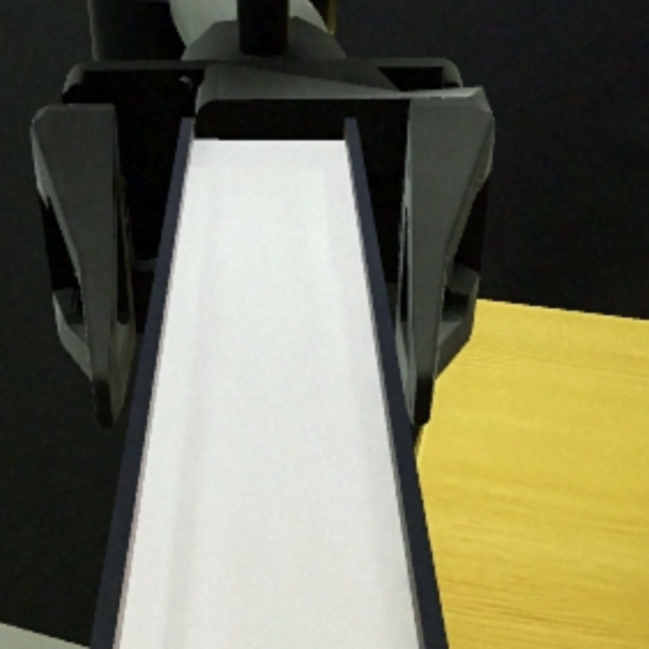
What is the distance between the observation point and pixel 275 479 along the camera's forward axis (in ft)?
0.420

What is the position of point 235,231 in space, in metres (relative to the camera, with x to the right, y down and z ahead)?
(-0.013, -0.013, 0.182)

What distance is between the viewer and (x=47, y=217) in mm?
314

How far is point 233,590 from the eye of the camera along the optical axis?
0.369 feet

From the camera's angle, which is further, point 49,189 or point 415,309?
point 49,189

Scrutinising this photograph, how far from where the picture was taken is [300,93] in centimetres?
31.2

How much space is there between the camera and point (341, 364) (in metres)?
0.149

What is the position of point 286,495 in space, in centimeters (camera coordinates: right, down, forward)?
(-0.4, 1.7, 12.6)

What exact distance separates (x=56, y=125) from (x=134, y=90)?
0.115 ft

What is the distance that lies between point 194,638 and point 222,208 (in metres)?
0.094

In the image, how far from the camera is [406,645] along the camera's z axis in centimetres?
10.7

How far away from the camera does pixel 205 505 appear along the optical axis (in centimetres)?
12.4

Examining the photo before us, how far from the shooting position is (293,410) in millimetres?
140

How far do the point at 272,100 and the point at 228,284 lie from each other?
14.6cm

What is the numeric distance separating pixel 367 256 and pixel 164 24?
24.4cm

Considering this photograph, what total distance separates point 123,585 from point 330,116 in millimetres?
212

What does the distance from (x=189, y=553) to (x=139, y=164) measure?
0.759ft

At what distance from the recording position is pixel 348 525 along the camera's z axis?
0.399ft

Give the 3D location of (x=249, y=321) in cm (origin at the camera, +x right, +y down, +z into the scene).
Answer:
(-0.9, 0.0, 15.8)
